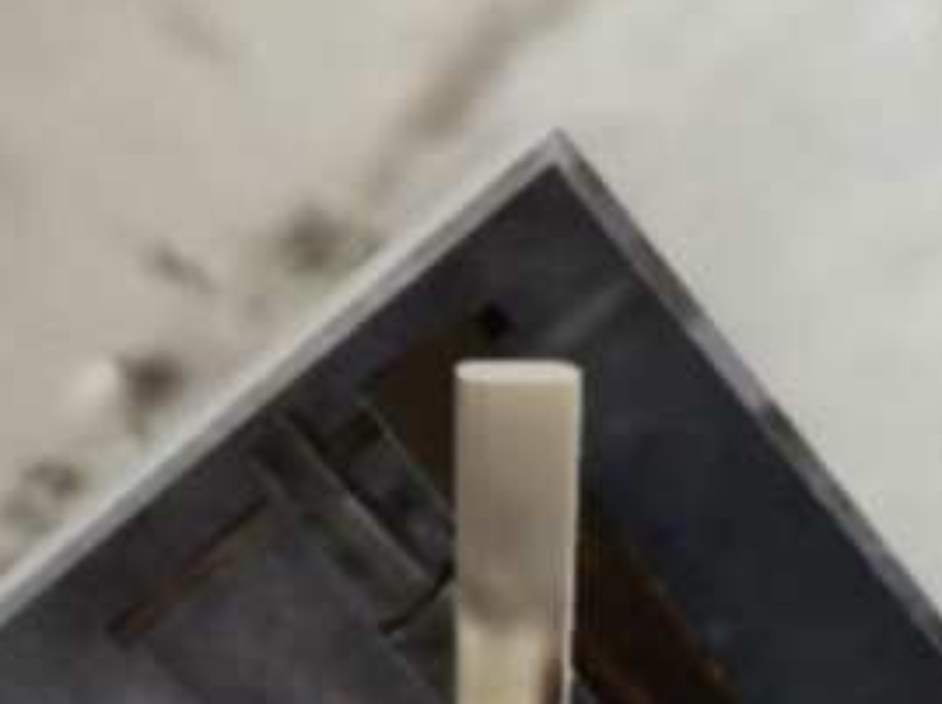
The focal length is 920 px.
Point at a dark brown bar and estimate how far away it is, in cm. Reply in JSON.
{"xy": [639, 653], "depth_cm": 14.6}
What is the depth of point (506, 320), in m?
0.135
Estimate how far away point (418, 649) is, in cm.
13.9
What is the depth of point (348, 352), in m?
0.143
